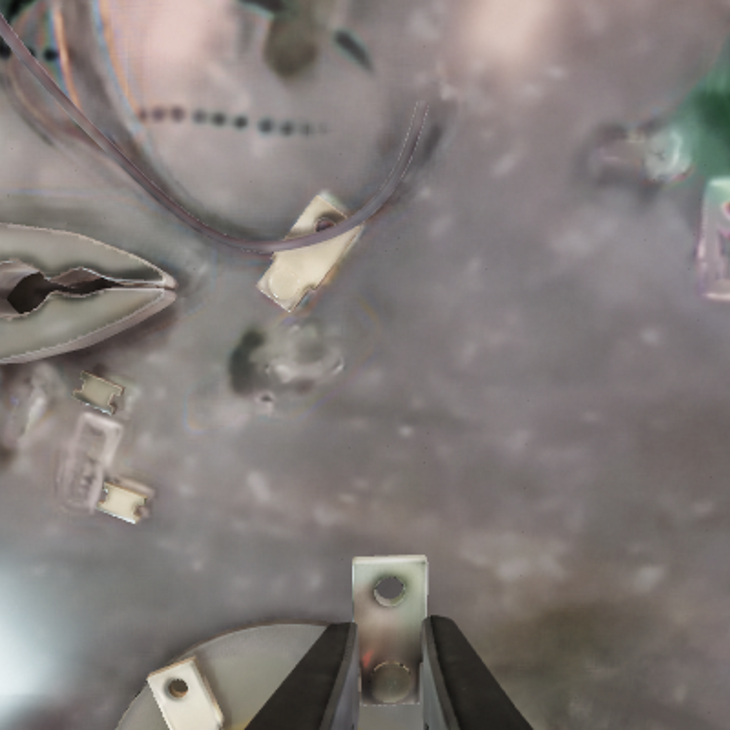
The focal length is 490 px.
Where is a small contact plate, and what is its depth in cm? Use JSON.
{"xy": [395, 681], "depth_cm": 8.3}
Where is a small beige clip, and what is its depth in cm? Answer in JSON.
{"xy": [92, 385], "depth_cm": 11.7}
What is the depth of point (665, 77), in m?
0.113
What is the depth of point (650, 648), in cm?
12.2
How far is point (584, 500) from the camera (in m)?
0.120
